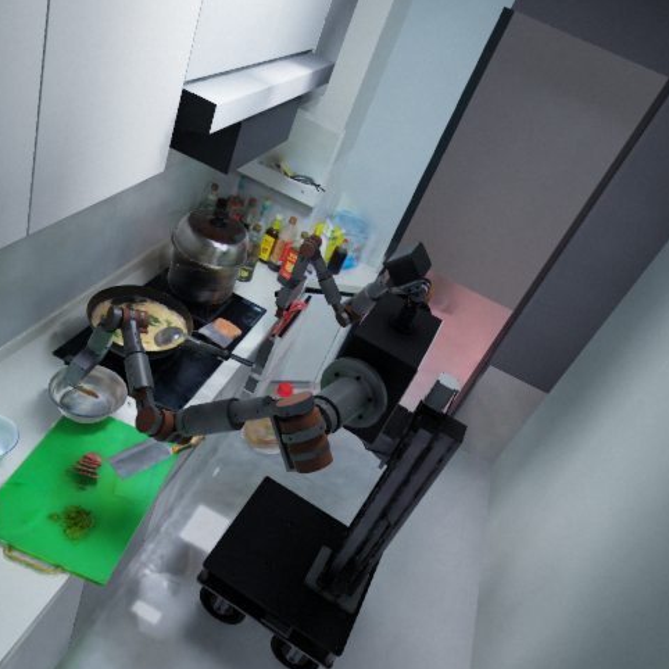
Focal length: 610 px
In terms of distance to the camera, between the steel steamer pot at x=215, y=286 and pixel x=265, y=121 the larger belongs to the steel steamer pot at x=215, y=286.
When the domed pot lid at x=206, y=225 and the green cutting board at x=17, y=500 are compared by distance to the camera, the closer is the green cutting board.
Seen from the camera, pixel x=97, y=548 lies at a depth of 1.45 m.
The depth of pixel x=325, y=648 is 1.92 m.
Measured from the camera, the farther of pixel x=297, y=271 and pixel x=304, y=335 is pixel x=304, y=335.
The z-distance from the camera to pixel x=333, y=428 is 1.33 m.
The real-world distance between pixel x=265, y=121 and the green cutting board at x=17, y=500 is approximately 1.18 m.
The camera's distance to pixel x=285, y=544 comes out to 2.14 m.
